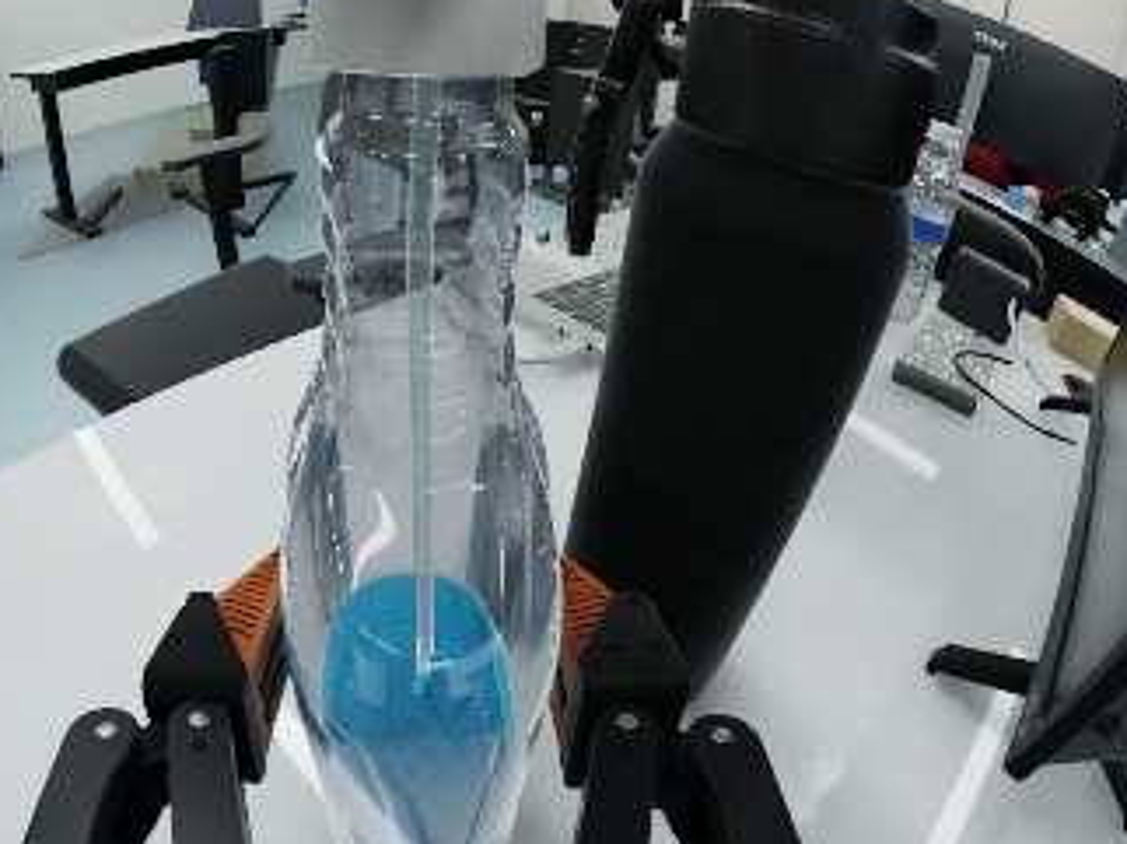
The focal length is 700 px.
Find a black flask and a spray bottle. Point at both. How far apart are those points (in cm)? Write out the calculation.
Black flask: at (789, 253), depth: about 13.4 cm
Spray bottle: at (432, 621), depth: about 11.9 cm
Difference in the image plane: about 10.7 cm
Depth difference = 13.4 - 11.9 = 1.5 cm
Total distance = sqrt(difference in the image plane^2 + depth difference^2) = sqrt(10.7^2 + 1.5^2) = 10.8 cm
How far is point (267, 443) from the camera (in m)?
0.378
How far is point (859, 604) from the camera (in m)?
0.316
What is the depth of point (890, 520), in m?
0.364
